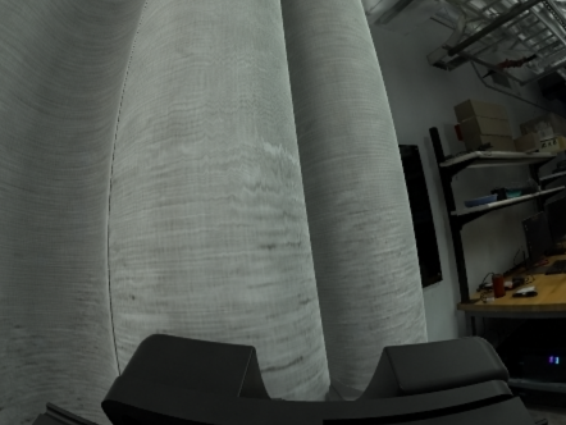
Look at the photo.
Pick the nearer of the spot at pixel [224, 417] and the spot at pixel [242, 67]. The spot at pixel [224, 417] sits closer.
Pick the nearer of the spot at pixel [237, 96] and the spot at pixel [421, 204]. The spot at pixel [237, 96] sits closer.
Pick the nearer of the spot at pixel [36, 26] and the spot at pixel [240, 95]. The spot at pixel [240, 95] sits closer.
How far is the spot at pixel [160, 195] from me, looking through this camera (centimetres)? Close to 9.3 cm.
